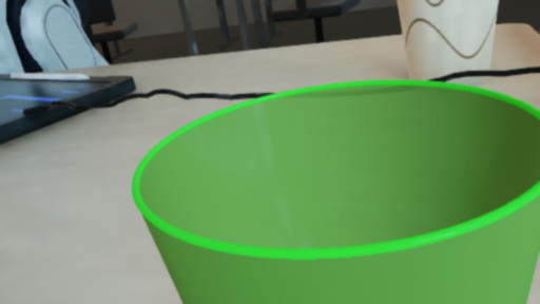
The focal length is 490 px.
Comparing the black charging cable at (160,91) with the tablet stylus at (69,77), the object at greater depth is the tablet stylus.
The spot at (448,4) lies at roughly 36cm from the camera.
As the crow flies, the tablet stylus at (69,77) to the black charging cable at (160,91) is 26cm.
When the spot at (154,292) and the spot at (330,67) are compared by camera distance, the farther is the spot at (330,67).
Seen from the camera, the spot at (58,25) lies at a depth of 90cm.
The spot at (134,283) is at a depth of 21cm.
